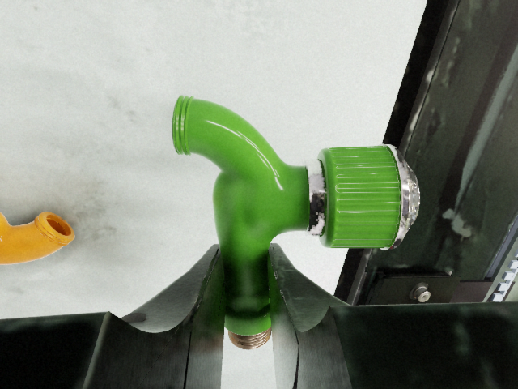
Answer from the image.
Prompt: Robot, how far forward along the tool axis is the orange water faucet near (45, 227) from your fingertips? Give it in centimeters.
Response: 2.0cm.

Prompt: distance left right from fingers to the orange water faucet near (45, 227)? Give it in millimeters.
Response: 97mm left.

